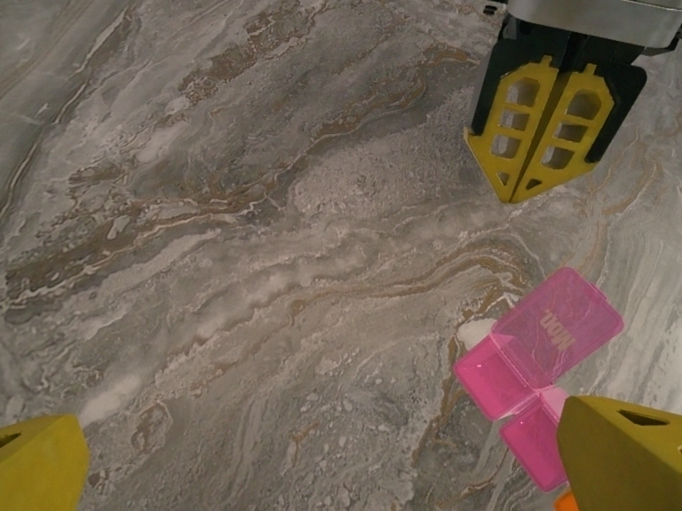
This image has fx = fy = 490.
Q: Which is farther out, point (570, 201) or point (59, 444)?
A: Point (570, 201).
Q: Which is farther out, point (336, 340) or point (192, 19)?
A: Point (192, 19).
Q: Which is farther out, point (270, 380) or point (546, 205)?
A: Point (546, 205).
